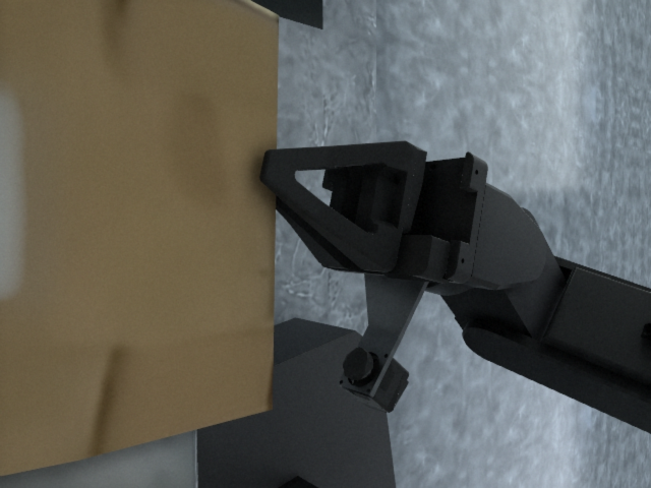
* **farther from camera (the point at (592,289) vs the point at (469,199)):** the point at (592,289)
* **the point at (206,398) to the point at (416,1) straight line:** 163.3 centimeters
* **the point at (44,378) camera depth:** 17.8 centimeters
